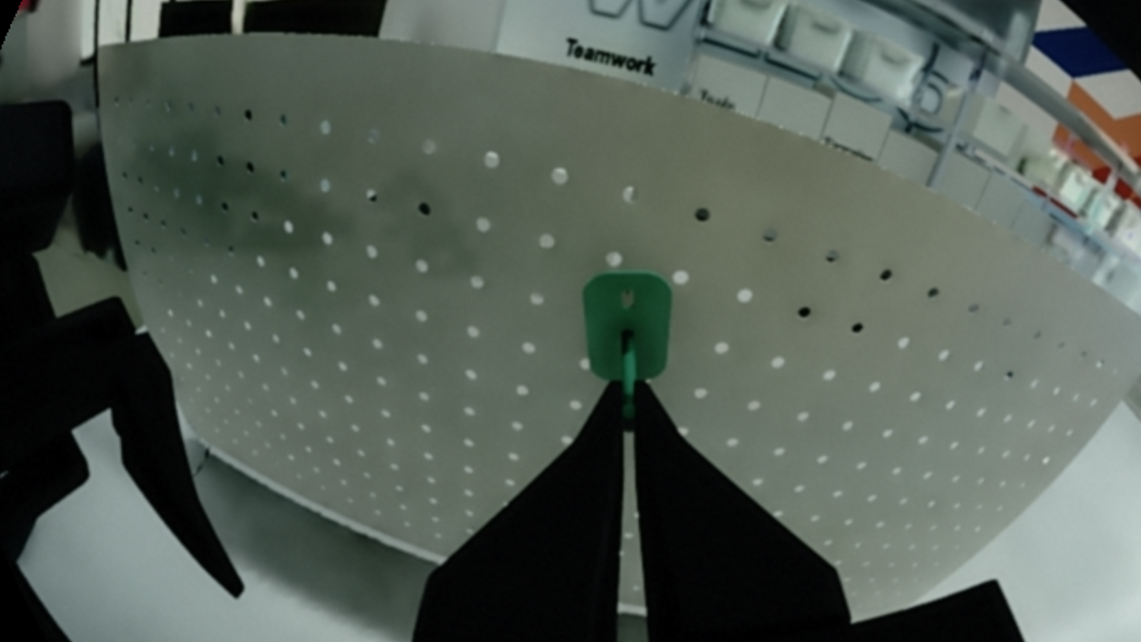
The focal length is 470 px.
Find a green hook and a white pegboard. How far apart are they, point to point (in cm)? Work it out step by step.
Green hook: pixel (629, 337), depth ≈ 13.1 cm
White pegboard: pixel (395, 84), depth ≈ 14.5 cm
Offset across the image ≈ 12.4 cm
Depth offset = 14.5 - 13.1 = 1.4 cm
Total distance = sqrt(offset across the image^2 + depth offset^2) = sqrt(12.4^2 + 1.4^2) = 12.5 cm
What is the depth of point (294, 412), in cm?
24.9
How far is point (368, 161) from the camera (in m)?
0.160
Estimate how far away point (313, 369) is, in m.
0.224
